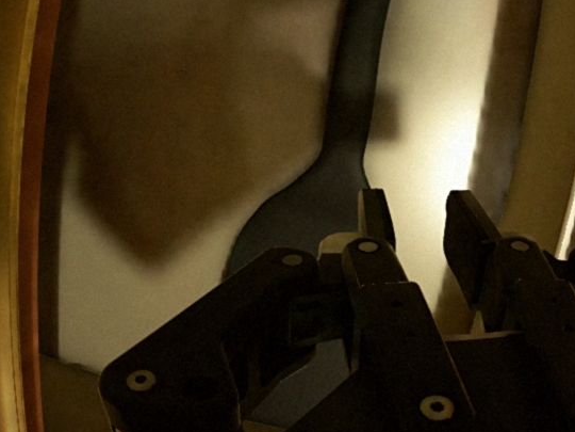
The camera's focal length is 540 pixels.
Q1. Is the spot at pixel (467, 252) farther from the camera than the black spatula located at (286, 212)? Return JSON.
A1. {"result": false}

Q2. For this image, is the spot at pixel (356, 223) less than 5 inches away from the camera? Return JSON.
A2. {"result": false}

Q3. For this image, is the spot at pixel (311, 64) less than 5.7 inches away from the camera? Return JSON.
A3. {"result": false}

